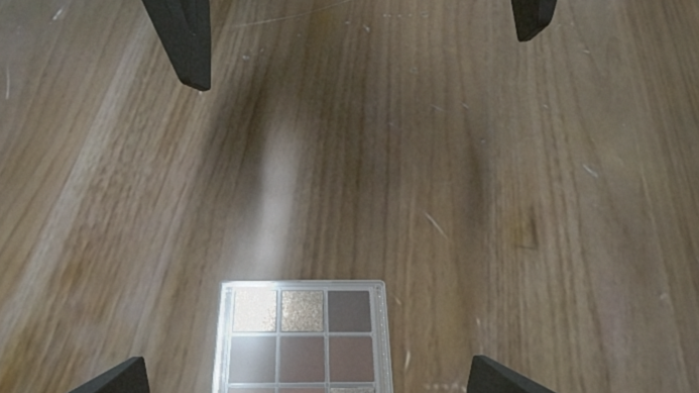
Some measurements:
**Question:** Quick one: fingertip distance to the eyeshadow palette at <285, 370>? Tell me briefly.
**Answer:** Roughly 4.4 cm.

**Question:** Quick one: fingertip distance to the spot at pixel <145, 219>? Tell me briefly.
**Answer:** Roughly 11.7 cm.

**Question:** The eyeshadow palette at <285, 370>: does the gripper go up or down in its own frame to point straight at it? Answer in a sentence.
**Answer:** Go down.

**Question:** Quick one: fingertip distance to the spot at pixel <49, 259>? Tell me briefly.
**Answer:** Roughly 13.7 cm.

